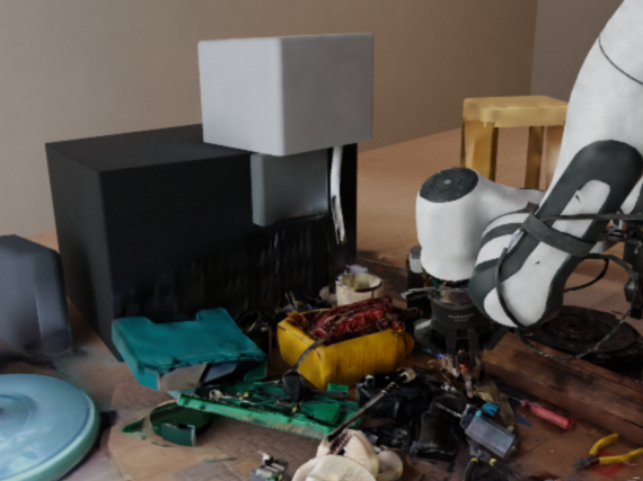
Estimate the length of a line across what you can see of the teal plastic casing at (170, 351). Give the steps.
True size ≈ 24.7 cm
Edge pixels: (122, 357), (253, 343)
Size in the image = √((253 − 122)² + (357 − 343)²) = 132 px
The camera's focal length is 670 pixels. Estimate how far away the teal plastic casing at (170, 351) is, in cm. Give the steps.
Distance = focal length × true size ÷ size in the image = 670 × 24.7 ÷ 132 = 125.4 cm
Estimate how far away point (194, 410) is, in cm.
116.7
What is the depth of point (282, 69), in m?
1.304
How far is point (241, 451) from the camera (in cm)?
107.6
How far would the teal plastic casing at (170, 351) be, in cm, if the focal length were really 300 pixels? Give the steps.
Distance = focal length × true size ÷ size in the image = 300 × 24.7 ÷ 132 = 56.1 cm
